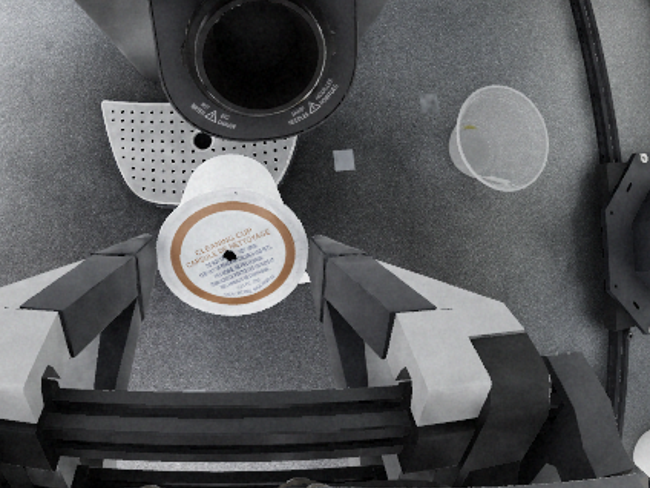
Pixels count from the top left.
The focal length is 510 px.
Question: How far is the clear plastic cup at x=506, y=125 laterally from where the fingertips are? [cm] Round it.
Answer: Right: 27 centimeters

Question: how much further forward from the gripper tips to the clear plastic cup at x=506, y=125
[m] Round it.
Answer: Roughly 0.29 meters

